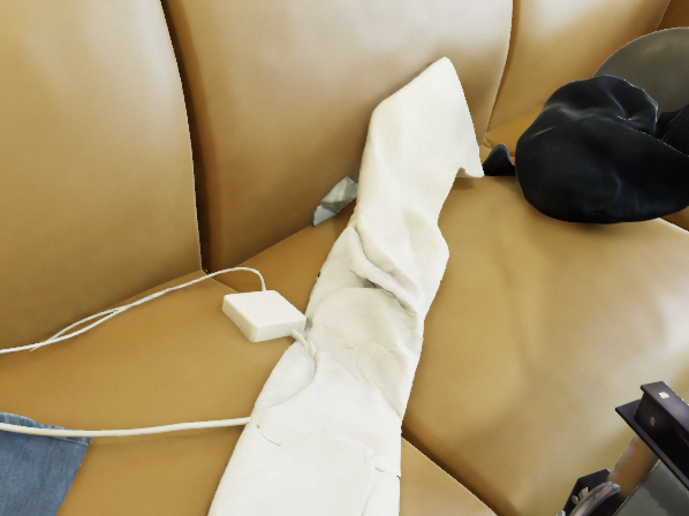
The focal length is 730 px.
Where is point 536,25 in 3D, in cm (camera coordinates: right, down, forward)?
(31.2, -37.7, 118.3)

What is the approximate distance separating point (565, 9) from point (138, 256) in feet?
2.67

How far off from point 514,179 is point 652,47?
27.9cm

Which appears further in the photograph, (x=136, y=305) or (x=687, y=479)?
(x=136, y=305)

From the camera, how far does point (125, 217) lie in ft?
2.59

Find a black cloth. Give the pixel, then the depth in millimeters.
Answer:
(587, 157), 981 millimeters

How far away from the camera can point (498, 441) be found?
2.412ft

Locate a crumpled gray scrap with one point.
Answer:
[337, 199]

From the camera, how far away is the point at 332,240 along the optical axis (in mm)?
989

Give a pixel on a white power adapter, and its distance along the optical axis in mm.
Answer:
(256, 324), 811 mm

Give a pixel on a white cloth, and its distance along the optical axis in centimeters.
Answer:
[331,513], 62.0 centimeters

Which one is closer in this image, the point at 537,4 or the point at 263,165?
the point at 263,165

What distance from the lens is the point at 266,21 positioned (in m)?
0.83

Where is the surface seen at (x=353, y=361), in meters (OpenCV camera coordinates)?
(0.010, 0.114, 0.805)

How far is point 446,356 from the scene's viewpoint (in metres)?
0.80

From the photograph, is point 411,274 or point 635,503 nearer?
point 635,503

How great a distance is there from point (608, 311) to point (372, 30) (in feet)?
1.50

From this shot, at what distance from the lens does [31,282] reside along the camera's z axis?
2.453ft

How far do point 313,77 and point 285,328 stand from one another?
12.15 inches

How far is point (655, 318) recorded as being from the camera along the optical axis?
2.864 feet

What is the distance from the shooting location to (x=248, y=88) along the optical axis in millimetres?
844
